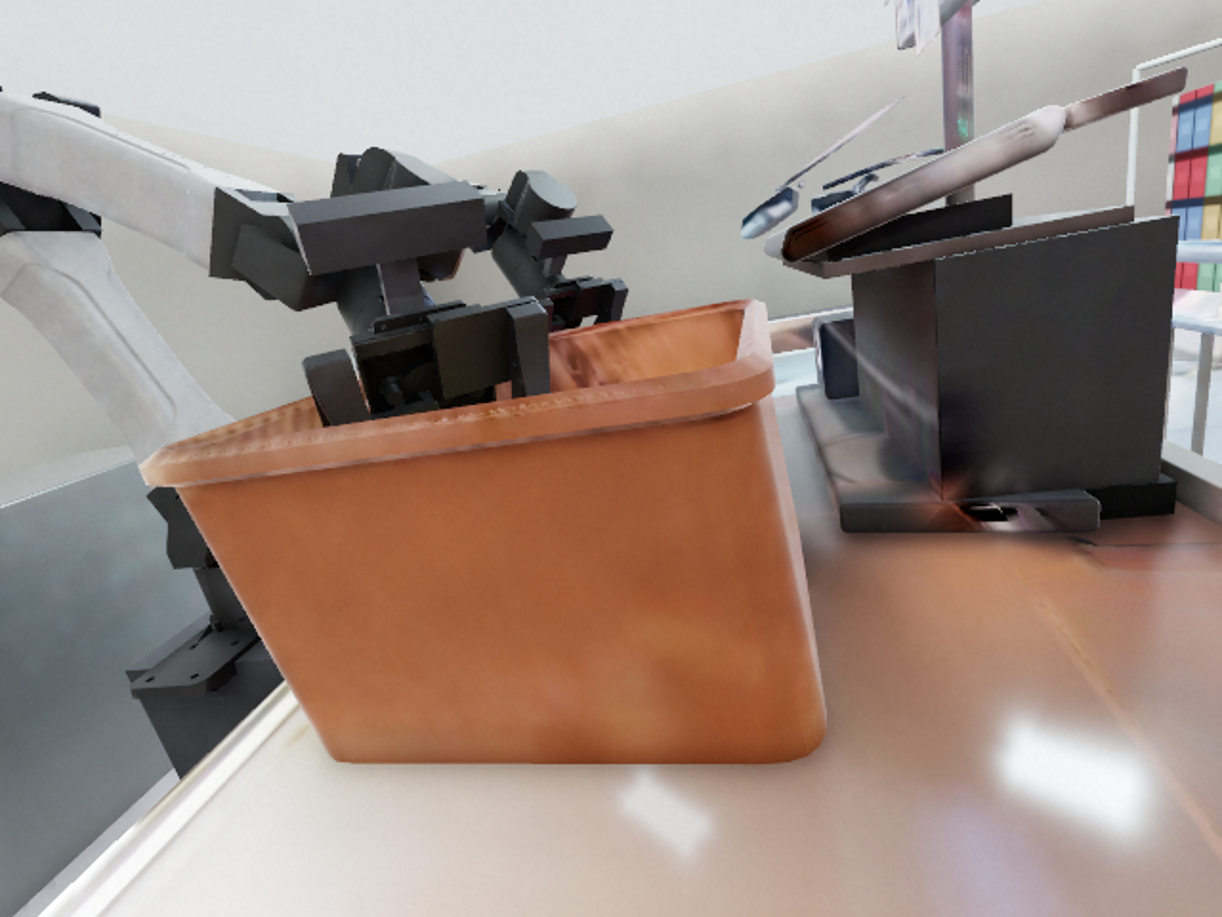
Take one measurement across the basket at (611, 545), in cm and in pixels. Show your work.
Actual span ≈ 27.0 cm
Edge pixels: (244, 608), (797, 525)
Span in pixels = sqrt((797 - 244)^2 + (608 - 525)^2) = 559 px
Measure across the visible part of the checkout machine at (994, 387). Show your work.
Actual span ≈ 19.8 cm
Edge pixels: (980, 233), (1008, 532)
Span in pixels = sqrt((1008 - 980)^2 + (532 - 233)^2) = 300 px
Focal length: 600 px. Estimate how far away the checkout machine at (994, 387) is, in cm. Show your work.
Depth = focal length * actual span / span in pixels = 600 * 19.8 / 300 = 39.6 cm
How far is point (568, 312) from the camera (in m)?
0.677
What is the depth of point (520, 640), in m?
0.275
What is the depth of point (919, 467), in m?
0.474
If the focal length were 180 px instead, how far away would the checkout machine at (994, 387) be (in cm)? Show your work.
Depth = focal length * actual span / span in pixels = 180 * 19.8 / 300 = 11.9 cm
